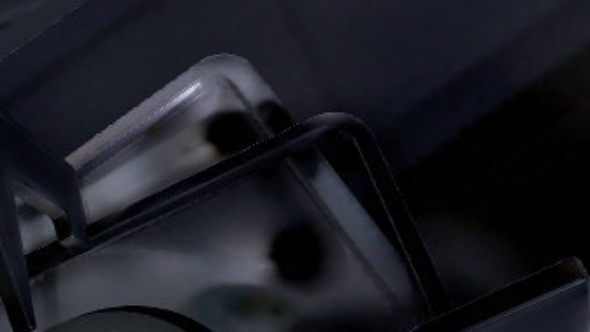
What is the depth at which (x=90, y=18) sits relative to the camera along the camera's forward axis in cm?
30.1

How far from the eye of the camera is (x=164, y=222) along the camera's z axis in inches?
9.70

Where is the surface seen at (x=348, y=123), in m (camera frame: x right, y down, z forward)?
(0.015, -0.012, 0.228)

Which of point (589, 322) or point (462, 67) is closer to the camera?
point (589, 322)

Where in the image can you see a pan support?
[538,327]

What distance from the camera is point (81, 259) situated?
0.805 ft

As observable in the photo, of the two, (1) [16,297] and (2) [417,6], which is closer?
(1) [16,297]

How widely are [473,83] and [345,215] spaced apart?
0.056 m

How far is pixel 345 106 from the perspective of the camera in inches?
9.74

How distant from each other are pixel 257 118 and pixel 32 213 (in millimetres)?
80

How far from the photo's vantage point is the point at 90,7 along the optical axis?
0.995ft

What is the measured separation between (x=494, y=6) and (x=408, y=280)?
0.094 metres

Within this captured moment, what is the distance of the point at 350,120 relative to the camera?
228 mm

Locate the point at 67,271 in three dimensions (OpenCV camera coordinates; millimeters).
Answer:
(-68, 32, 244)

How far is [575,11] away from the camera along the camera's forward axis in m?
0.237

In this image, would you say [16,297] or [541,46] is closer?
[16,297]

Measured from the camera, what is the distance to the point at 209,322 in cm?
22.0

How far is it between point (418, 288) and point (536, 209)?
39 mm
